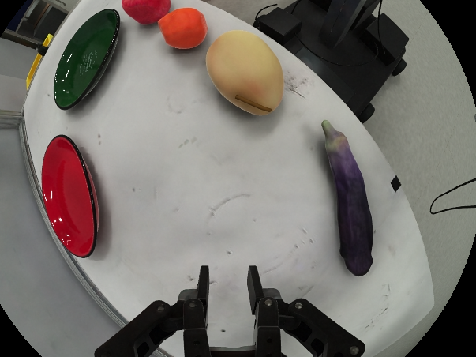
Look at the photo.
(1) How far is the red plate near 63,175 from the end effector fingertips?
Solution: ~15.3 in
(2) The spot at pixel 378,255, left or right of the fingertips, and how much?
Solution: Right by 8.4 in
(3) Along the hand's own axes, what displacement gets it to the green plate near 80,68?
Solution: Left by 12.1 in, up by 11.1 in and forward by 6.5 in
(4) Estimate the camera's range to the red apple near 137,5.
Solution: ~6.2 in
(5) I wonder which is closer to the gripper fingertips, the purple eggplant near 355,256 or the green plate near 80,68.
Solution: The purple eggplant
